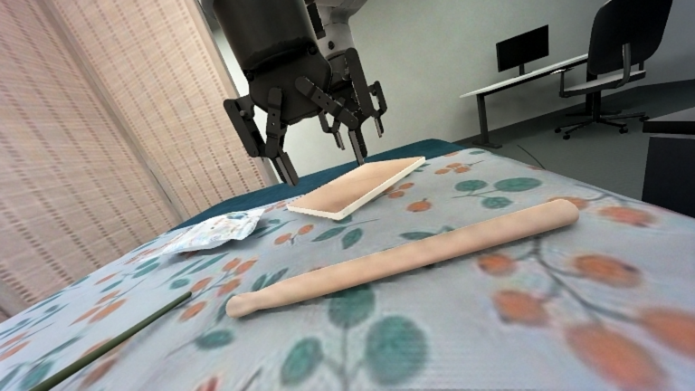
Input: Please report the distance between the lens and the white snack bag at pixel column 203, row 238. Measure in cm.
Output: 27 cm.
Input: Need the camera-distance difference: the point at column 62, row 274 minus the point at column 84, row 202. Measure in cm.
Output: -9 cm.
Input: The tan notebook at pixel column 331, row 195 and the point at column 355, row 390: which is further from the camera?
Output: The tan notebook at pixel column 331, row 195.
